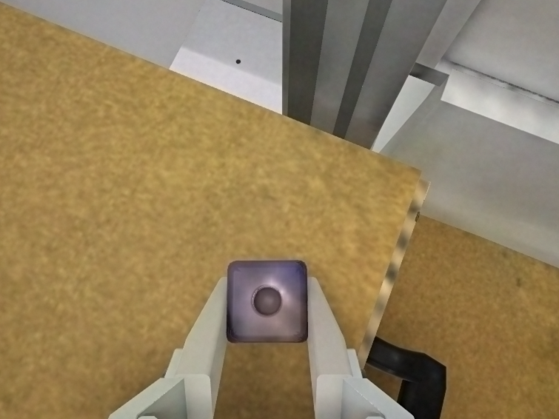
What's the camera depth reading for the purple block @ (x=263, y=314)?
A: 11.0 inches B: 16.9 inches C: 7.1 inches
C
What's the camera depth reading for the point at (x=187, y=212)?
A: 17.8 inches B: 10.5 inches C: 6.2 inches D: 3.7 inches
B
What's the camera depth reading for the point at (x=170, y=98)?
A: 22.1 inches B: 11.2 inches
B
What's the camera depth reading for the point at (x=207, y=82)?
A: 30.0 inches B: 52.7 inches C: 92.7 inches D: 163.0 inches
A
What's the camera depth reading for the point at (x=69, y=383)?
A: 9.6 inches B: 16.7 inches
A
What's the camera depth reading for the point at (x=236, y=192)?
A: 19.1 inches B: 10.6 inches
B
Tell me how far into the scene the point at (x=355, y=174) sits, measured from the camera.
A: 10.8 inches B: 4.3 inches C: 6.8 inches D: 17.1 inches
A
